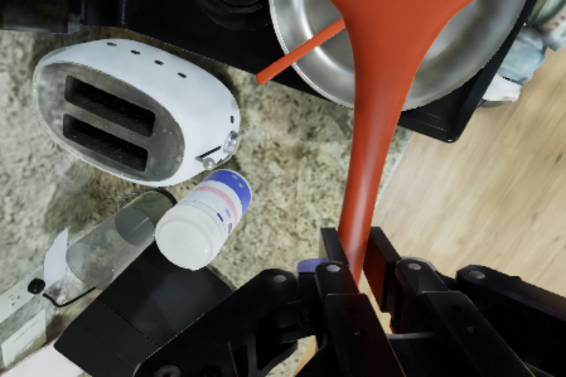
How much is the distance from the wipes canister at (196, 225) to the transparent water tank at (134, 223) (centimeters)?
17.9 centimetres

Width of the white toaster at (105, 101) please. [centimeters]
22.2 centimetres

Does the wipes canister measure less than 4.8 centimetres from side to side?
no

